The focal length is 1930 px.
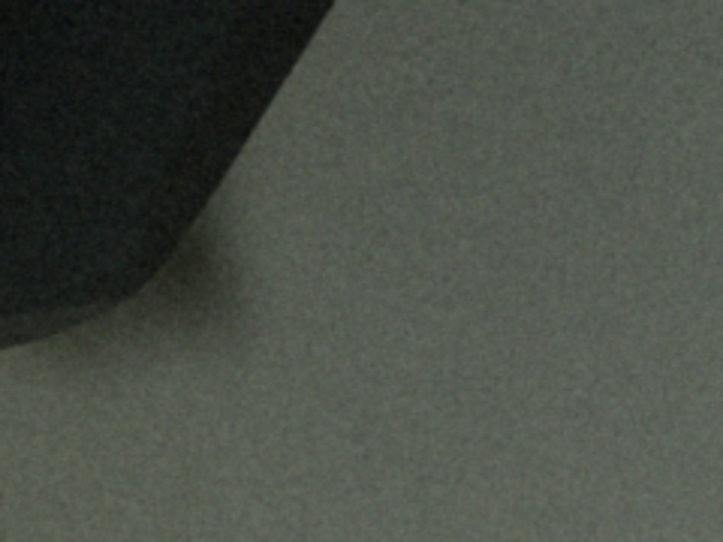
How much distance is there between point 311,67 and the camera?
102.3 centimetres

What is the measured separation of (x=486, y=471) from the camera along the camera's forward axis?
101.7 centimetres

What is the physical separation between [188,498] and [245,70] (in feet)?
0.922

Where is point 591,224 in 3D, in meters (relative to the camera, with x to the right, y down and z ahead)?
(0.118, -0.024, 0.985)

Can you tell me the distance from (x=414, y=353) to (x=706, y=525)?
0.174m

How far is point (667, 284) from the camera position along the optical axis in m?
0.977

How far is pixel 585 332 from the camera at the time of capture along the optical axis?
0.992 meters

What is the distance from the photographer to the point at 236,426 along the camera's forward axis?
1.058 meters

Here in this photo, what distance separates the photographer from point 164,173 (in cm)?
89.5

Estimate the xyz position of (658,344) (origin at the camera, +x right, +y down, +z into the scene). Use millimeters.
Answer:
(151, 37, 981)

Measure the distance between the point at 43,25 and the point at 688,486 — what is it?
45.6 centimetres

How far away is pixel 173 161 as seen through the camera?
0.895m

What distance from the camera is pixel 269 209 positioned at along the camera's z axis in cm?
103.9

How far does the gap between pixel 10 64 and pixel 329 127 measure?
361 millimetres

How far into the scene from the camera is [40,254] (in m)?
0.824

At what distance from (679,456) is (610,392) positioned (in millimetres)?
47

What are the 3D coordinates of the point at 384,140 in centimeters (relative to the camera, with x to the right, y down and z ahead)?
(1.2, -6.9, 101.5)

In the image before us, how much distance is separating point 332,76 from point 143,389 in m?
0.207
